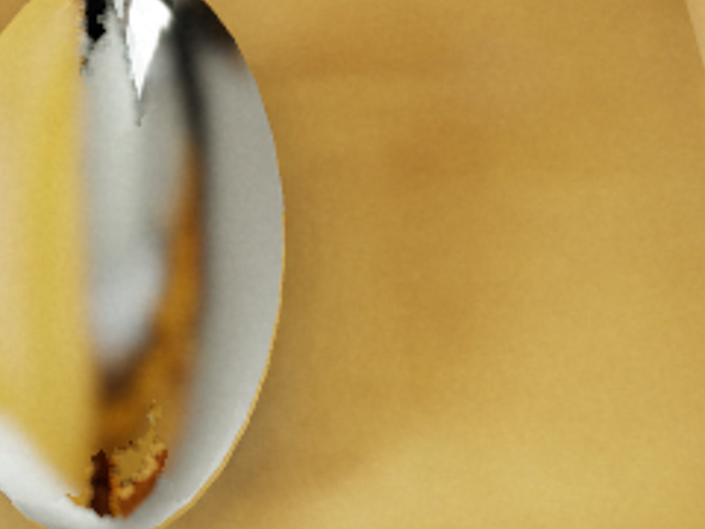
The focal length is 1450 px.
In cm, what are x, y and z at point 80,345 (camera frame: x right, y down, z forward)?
(-2.8, 0.8, 14.6)

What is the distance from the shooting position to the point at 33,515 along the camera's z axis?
5.10 inches

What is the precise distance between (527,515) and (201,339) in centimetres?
3.6

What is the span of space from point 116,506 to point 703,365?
0.204 ft

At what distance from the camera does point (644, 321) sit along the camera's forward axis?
15.5 centimetres

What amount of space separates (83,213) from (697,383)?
6.6cm

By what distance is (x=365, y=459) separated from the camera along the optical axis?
0.468ft

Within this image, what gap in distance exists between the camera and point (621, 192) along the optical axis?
0.165 meters

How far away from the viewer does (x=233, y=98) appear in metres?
0.149

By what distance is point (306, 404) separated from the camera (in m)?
0.146

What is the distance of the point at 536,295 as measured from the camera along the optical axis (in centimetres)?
15.6

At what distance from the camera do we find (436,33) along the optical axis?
179 mm

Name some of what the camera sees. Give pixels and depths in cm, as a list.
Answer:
- spoon (124, 98): 15.7 cm

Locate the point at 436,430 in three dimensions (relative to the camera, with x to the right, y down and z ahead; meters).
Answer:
(0.008, 0.017, 0.145)
